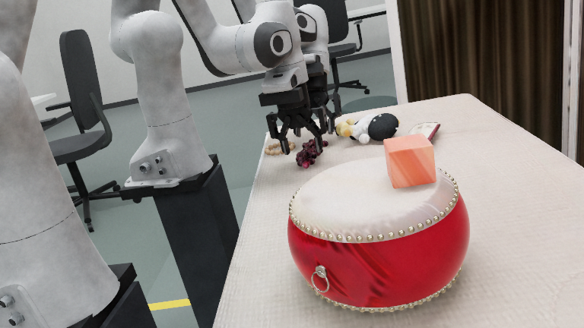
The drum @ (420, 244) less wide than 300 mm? Yep
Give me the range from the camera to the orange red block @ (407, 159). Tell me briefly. Somewhere near 521 mm.
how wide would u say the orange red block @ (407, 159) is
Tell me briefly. The orange red block @ (407, 159): about 60 mm.
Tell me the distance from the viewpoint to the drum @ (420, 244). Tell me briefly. Estimated at 476 mm.
